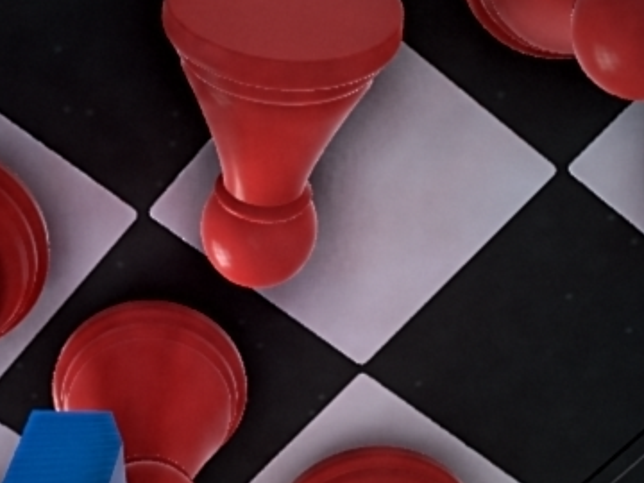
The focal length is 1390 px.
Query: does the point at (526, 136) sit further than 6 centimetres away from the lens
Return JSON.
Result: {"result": true}
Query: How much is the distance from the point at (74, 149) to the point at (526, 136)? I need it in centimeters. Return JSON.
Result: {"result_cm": 3.3}
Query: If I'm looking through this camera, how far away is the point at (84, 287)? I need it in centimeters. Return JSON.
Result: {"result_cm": 10.4}
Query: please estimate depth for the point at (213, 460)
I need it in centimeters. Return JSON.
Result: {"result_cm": 11.2}
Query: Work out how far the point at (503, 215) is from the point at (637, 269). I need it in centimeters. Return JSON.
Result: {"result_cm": 1.2}
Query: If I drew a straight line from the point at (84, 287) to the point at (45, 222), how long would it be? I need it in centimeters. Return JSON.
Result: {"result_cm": 0.6}
